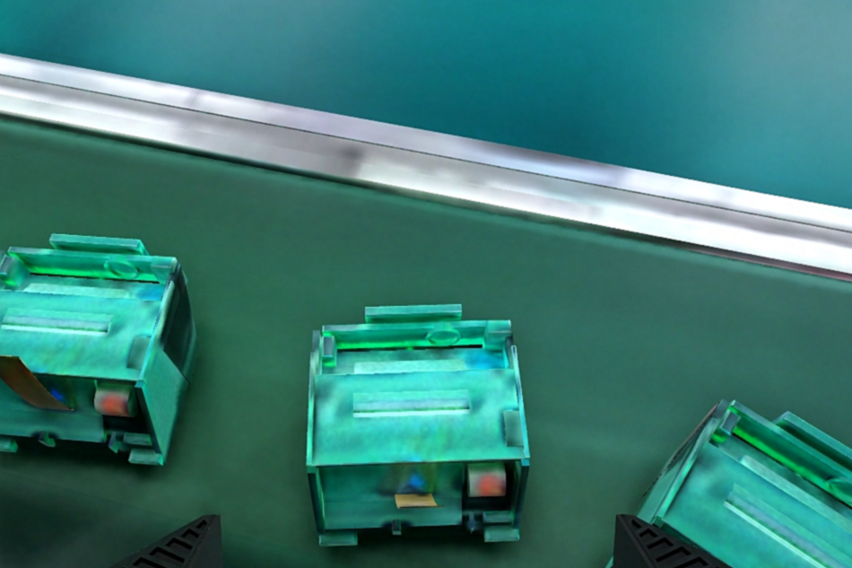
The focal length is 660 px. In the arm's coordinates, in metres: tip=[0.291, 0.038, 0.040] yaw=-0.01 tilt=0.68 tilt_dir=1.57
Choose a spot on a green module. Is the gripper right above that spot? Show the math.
Green module: pixel (397, 412)
Going straight down, the gripper lands at: (414, 542)
Gap right in the picture: about -0.006 m
Gap up in the picture: about 0.035 m
Picture right, in the arm's axes = (cos(yaw), sin(yaw)) = (cos(-0.01), sin(-0.01)) = (1.000, -0.010)
Picture up, in the arm's axes = (-sin(yaw), cos(yaw)) = (0.010, 1.000)
Move = gap right * picture right + gap up * picture up = -0.006 * (1.000, -0.010) + 0.035 * (0.010, 1.000) = (-0.006, 0.035) m
New position = tip + move = (0.291, 0.038) + (-0.006, 0.035) = (0.285, 0.073) m
Length of the move = sqrt((-0.006)^2 + 0.035^2) = 0.036 m
Lined up (within 0.02 m)? 0.036 >= 0.02, so no
